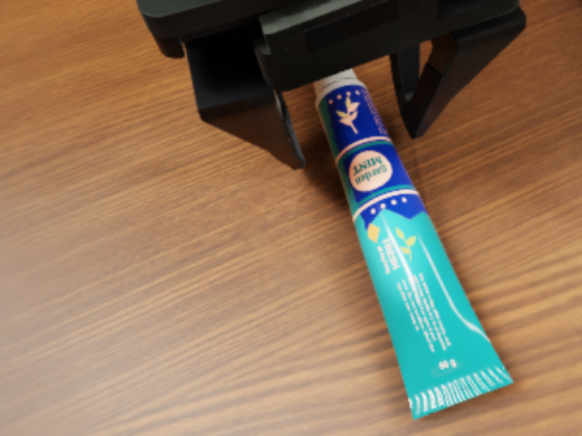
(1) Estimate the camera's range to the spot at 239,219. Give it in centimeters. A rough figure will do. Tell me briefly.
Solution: The distance between the lens and the spot at 239,219 is 24 centimetres.
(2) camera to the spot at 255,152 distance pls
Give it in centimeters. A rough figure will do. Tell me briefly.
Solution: The estimated depth of the spot at 255,152 from the camera is 25 centimetres.
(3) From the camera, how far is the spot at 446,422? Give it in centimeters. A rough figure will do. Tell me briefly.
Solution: Relative to the camera, the spot at 446,422 sits at a depth of 20 centimetres.
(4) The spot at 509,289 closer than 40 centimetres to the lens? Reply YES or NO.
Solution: YES
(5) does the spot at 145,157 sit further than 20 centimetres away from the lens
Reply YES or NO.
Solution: YES
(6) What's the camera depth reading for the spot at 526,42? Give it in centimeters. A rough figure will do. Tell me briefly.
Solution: Along the camera's viewing axis, the spot at 526,42 is 26 centimetres out.
